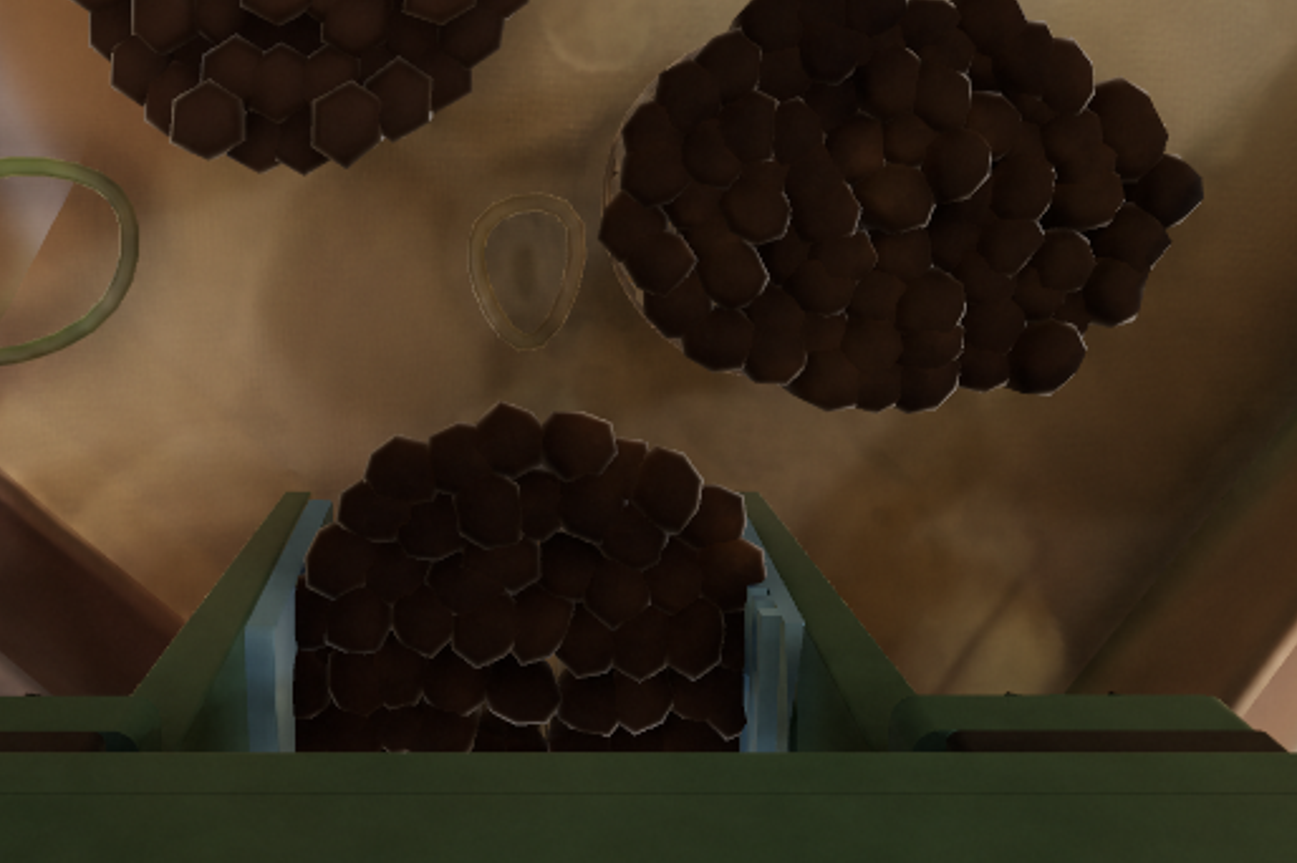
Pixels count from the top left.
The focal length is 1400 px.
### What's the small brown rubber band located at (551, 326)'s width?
1.7 cm.

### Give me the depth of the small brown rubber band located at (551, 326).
21.2 cm.

